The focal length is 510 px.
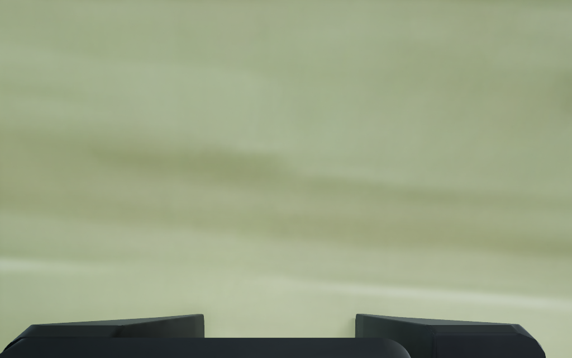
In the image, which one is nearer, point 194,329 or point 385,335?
point 385,335

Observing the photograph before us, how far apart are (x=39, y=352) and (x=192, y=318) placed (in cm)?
6.4

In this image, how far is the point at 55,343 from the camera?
0.285ft

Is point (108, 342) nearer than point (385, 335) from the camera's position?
Yes

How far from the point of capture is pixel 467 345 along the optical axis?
90 millimetres

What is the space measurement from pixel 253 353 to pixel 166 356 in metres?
0.014

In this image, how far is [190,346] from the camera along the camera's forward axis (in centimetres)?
8.6

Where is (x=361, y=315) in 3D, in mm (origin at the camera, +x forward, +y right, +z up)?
(153, 22, -40)

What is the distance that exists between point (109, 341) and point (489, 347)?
0.066 m

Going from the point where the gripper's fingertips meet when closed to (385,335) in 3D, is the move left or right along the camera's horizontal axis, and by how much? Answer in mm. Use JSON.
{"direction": "right", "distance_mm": 26}

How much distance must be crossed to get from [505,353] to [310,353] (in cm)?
3.5

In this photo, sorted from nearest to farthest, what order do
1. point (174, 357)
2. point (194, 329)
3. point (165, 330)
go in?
point (174, 357) < point (165, 330) < point (194, 329)

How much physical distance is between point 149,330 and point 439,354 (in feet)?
0.191

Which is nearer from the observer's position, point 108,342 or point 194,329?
point 108,342

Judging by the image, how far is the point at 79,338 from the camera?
8.8cm

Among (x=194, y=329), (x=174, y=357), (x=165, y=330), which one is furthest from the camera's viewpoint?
(x=194, y=329)

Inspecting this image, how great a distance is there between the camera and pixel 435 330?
0.091 metres

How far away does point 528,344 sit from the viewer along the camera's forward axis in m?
0.090

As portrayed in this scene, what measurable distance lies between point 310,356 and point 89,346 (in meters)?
0.037

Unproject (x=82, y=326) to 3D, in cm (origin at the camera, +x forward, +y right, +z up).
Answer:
(9.2, -3.6, -2.7)

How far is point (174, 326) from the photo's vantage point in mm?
127

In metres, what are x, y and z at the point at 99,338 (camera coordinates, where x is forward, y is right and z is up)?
(0.088, -0.032, -0.027)

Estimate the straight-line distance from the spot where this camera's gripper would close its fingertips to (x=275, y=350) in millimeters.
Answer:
84

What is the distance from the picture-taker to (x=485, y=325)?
93mm

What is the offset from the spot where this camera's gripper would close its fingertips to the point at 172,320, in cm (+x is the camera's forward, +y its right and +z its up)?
(-4.1, -2.6, 1.6)

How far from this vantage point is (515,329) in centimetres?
9.2
